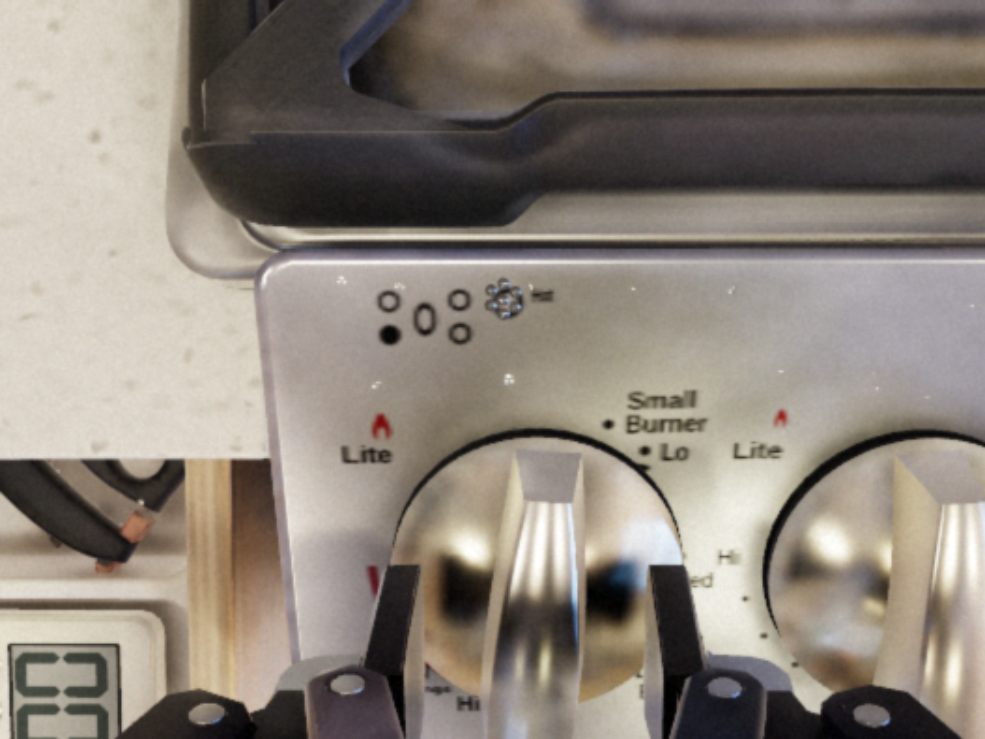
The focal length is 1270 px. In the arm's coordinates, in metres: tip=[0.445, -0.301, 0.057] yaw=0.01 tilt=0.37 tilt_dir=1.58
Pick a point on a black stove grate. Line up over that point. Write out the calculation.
Black stove grate: at (326, 137)
Going straight down, the gripper lands at: (540, 605)
Error right in the image ~ -0.034 m
Error up in the image ~ 0.078 m
Image right, in the arm's axes = (cos(yaw), sin(yaw)) = (cos(0.01), sin(0.01)) = (1.000, 0.010)
Image up, in the arm's axes = (-sin(yaw), cos(yaw)) = (-0.010, 1.000)
Move = error right * image right + error up * image up = -0.034 * (1.000, 0.010) + 0.078 * (-0.010, 1.000) = (-0.035, 0.078) m
New position = tip + move = (0.445, -0.301) + (-0.035, 0.078) = (0.410, -0.223) m
Distance to move = sqrt((-0.035)**2 + 0.078**2) = 0.085 m
Already lined up (within 0.02 m)? 0.085 >= 0.02, so no
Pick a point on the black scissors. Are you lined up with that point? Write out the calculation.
Black scissors: at (107, 537)
Going straight down, the gripper lands at: (540, 605)
Error right in the image ~ -0.126 m
Error up in the image ~ 0.003 m
Image right, in the arm's axes = (cos(yaw), sin(yaw)) = (cos(0.01), sin(0.01)) = (1.000, 0.010)
Image up, in the arm's axes = (-sin(yaw), cos(yaw)) = (-0.010, 1.000)
Move = error right * image right + error up * image up = -0.126 * (1.000, 0.010) + 0.003 * (-0.010, 1.000) = (-0.126, 0.002) m
New position = tip + move = (0.445, -0.301) + (-0.126, 0.002) = (0.319, -0.299) m
Distance to move = sqrt((-0.126)**2 + 0.002**2) = 0.126 m
Lined up (within 0.02 m)? 0.126 >= 0.02, so no
